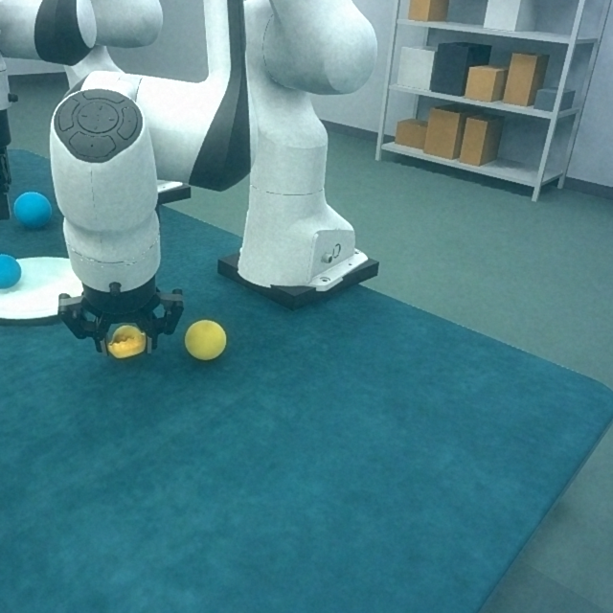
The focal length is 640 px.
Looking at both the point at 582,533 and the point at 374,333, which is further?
the point at 582,533

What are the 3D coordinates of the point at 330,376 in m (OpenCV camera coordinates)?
(0.030, 0.087, 0.793)

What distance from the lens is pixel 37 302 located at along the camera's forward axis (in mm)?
905

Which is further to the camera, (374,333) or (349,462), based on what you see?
(374,333)

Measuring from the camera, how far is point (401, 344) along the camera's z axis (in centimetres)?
87.7

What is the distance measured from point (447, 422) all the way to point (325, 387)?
149mm

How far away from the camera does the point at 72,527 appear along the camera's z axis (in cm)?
55.4

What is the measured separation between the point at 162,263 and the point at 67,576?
619mm

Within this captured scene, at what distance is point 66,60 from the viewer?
0.846m

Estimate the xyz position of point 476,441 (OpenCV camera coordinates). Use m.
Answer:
(0.186, 0.147, 0.700)

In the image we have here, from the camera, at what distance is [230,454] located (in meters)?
0.652

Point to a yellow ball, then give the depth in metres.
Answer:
(201, 346), 0.777 metres

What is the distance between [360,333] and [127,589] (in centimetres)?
48.4

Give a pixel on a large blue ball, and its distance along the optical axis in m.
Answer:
(27, 208), 1.119 m

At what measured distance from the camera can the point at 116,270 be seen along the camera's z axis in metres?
0.601

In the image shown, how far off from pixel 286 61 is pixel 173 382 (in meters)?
0.424

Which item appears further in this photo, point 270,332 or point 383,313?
point 383,313

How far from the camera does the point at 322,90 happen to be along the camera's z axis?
2.682 ft

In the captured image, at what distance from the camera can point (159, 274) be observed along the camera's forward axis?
1.021 meters
